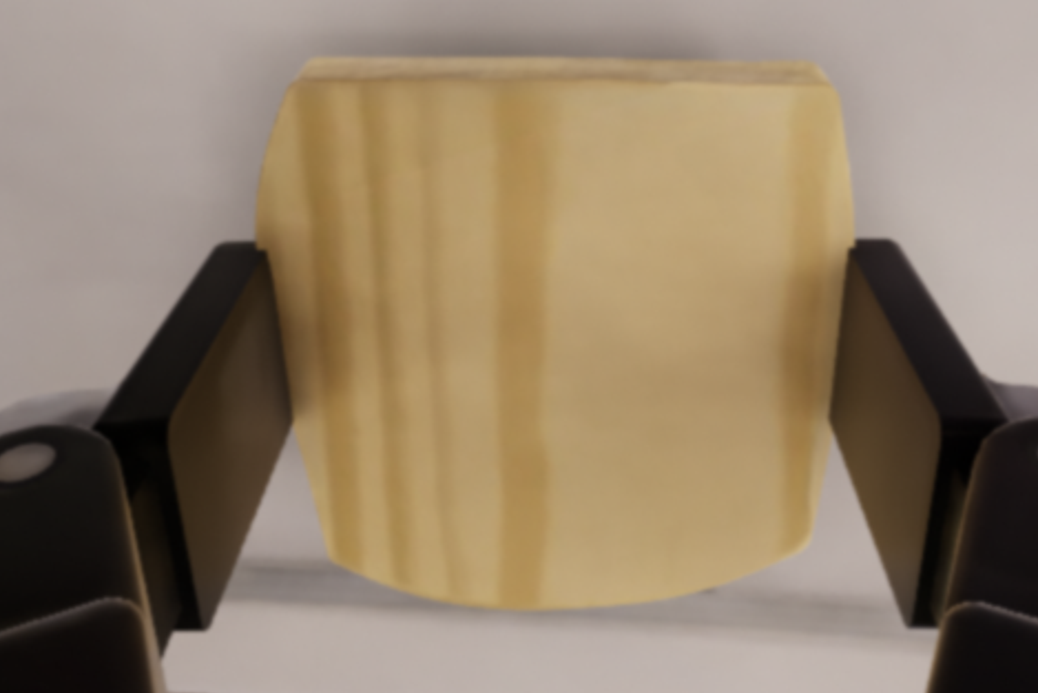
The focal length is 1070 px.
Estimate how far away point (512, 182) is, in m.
0.111
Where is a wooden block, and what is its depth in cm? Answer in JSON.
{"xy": [558, 246], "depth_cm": 11.4}
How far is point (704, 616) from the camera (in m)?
0.166
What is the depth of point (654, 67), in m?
0.112
